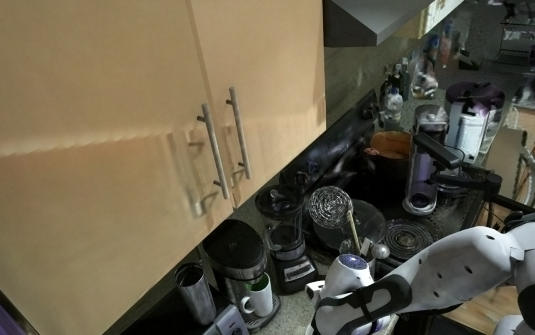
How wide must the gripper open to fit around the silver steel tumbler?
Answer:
2.9 in
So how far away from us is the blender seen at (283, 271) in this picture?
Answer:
52.3 in
